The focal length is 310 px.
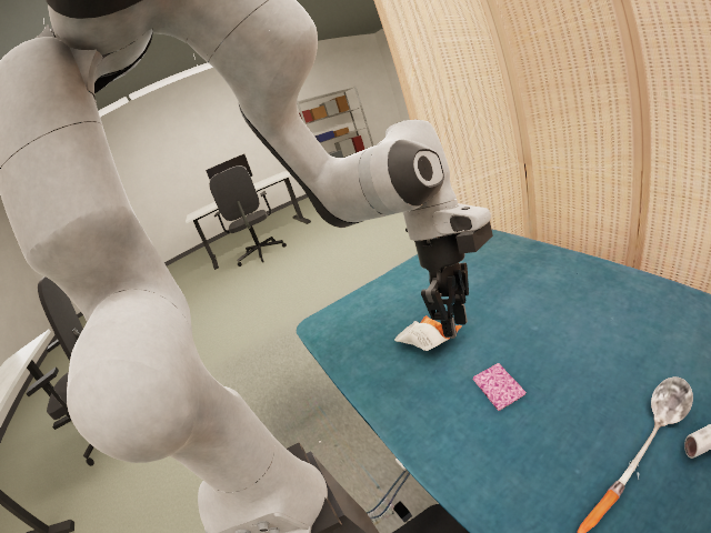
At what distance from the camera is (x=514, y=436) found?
0.380 m

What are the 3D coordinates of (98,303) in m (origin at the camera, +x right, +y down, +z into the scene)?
(-0.235, 0.034, 0.216)

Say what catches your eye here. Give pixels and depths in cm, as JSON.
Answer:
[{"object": "ladle", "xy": [669, 394], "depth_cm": 28.2}, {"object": "pink card", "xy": [509, 392], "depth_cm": 44.8}]

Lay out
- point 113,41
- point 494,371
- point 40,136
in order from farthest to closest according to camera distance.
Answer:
point 494,371 → point 113,41 → point 40,136

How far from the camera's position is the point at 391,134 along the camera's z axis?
15.74 inches

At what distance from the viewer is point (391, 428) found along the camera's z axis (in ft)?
1.550

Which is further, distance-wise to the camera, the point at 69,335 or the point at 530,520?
the point at 69,335

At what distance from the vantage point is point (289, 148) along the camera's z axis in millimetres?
365

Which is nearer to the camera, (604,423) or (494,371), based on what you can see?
(604,423)

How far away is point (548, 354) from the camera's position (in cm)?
48.7

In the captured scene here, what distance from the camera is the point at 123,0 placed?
117mm

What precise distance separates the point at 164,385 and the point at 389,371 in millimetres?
489

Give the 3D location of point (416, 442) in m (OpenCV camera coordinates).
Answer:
(0.096, 0.278, 0.434)

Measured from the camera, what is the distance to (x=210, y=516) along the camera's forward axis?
295 millimetres

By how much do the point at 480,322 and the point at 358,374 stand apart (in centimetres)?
28.2

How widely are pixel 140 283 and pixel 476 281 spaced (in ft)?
2.395

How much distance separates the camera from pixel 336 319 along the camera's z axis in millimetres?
807

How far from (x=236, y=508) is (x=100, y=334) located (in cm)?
28.7
